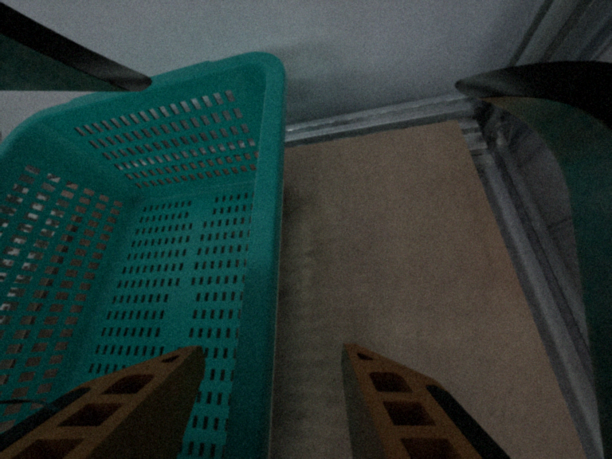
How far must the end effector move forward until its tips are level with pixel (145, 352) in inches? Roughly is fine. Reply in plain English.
Ignoring sideways offset, pixel (145, 352) is ahead of the fingertips along the gripper's axis by 3 in.
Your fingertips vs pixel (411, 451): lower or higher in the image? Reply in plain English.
The fingertips are higher in the image.
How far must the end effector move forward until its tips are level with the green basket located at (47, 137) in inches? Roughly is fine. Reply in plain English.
Ignoring sideways offset, the green basket located at (47, 137) is ahead of the fingertips along the gripper's axis by 6 in.
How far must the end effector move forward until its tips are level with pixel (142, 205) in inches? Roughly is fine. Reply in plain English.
Ignoring sideways offset, pixel (142, 205) is ahead of the fingertips along the gripper's axis by 8 in.
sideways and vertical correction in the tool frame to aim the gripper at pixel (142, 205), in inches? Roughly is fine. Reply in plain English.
The alignment correction needed for pixel (142, 205) in the tool frame is 8 in left and 1 in up.
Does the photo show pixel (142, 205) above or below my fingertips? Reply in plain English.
In the photo, pixel (142, 205) is above the fingertips.
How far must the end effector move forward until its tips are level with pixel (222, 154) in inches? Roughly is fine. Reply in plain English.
Ignoring sideways offset, pixel (222, 154) is ahead of the fingertips along the gripper's axis by 6 in.
